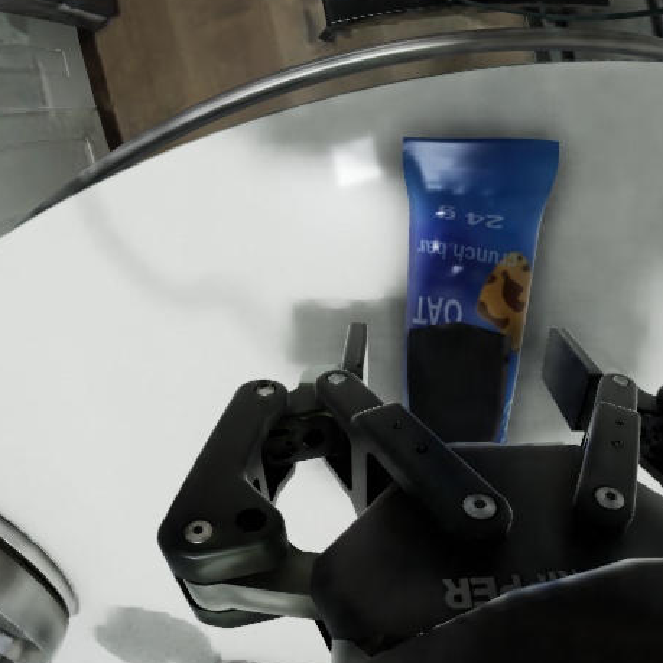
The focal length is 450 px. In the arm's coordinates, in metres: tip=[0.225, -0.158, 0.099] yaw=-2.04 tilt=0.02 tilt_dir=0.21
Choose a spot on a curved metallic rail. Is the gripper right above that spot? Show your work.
Curved metallic rail: at (298, 75)
Spot straight below the gripper: (454, 334)
Error right in the picture ≈ -0.075 m
Error up in the picture ≈ 0.109 m
Picture right, in the arm's axes = (cos(yaw), sin(yaw)) = (cos(-2.04), sin(-2.04)) = (-0.452, -0.892)
Picture up, in the arm's axes = (-sin(yaw), cos(yaw)) = (0.892, -0.452)
Move = error right · picture right + error up · picture up = -0.075 · (-0.452, -0.892) + 0.109 · (0.892, -0.452) = (0.131, 0.018) m
New position = tip + move = (0.225, -0.158) + (0.131, 0.018) = (0.356, -0.140) m
Length of the move = √(0.131² + 0.018²) = 0.132 m
Lined up (within 0.02 m)? 0.132 ≥ 0.02, so no
